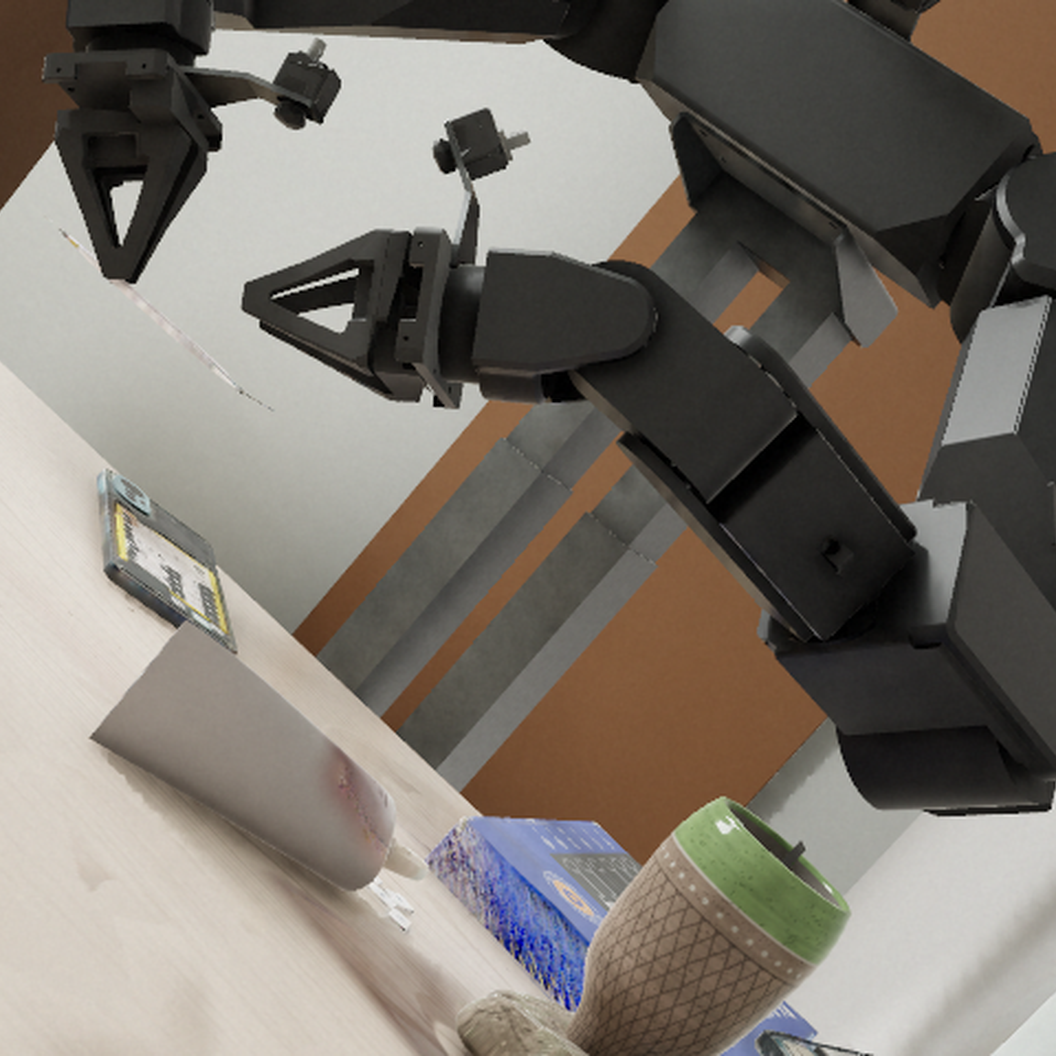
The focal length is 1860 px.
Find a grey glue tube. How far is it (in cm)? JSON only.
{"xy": [293, 764], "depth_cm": 66.8}
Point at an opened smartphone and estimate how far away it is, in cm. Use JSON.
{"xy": [133, 542], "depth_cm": 89.2}
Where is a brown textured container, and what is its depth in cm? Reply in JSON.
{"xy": [676, 929], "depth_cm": 62.5}
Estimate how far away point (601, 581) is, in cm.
139.2
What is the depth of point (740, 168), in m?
1.34
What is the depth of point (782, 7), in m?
1.27
